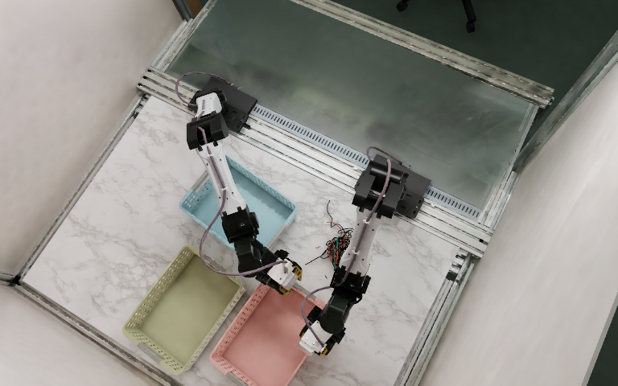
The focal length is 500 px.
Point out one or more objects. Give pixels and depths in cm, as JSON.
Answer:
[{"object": "green basket", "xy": [192, 285], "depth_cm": 145.7}]

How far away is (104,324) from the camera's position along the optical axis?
1.450 meters

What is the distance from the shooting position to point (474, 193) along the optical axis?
1462mm

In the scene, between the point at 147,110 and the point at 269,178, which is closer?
the point at 269,178

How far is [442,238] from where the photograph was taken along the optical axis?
1434mm

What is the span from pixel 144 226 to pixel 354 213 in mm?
645

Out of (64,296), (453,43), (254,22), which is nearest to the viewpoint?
(64,296)

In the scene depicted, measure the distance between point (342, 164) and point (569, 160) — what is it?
0.727 m

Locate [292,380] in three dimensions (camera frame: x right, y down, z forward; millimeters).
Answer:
(-45, 511, 1353)

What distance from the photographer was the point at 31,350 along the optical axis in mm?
1119

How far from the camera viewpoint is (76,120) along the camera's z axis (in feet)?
5.002

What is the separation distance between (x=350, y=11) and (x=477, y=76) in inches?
18.98

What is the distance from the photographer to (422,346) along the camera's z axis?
1.365m

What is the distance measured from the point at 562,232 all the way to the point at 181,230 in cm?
109.4

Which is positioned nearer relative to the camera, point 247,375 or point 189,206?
point 247,375

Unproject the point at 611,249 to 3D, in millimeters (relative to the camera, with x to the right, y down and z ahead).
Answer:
(315, 59, 517)

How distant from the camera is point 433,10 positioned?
8.481ft

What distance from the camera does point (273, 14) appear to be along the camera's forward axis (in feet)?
5.660
